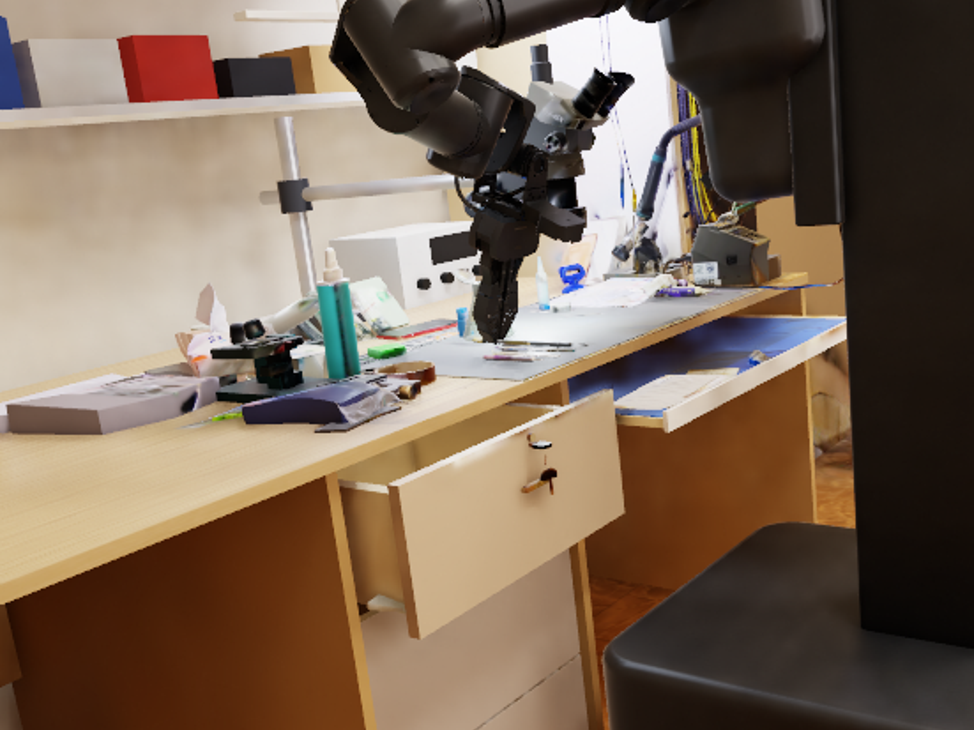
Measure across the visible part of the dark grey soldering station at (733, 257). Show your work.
Physical size ≈ 12.9 cm
Edge pixels: (708, 286), (756, 232)
Size in the image = √((756 - 708)² + (286 - 232)²) = 72 px
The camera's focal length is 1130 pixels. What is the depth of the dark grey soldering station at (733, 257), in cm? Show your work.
Distance = focal length × physical size / size in the image = 1130 × 12.9 / 72 = 202.5 cm
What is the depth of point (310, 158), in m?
2.31
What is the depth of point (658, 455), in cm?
243.8
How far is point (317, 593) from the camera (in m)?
1.30
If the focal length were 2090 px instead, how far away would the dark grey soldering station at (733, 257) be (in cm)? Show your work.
Distance = focal length × physical size / size in the image = 2090 × 12.9 / 72 = 374.5 cm
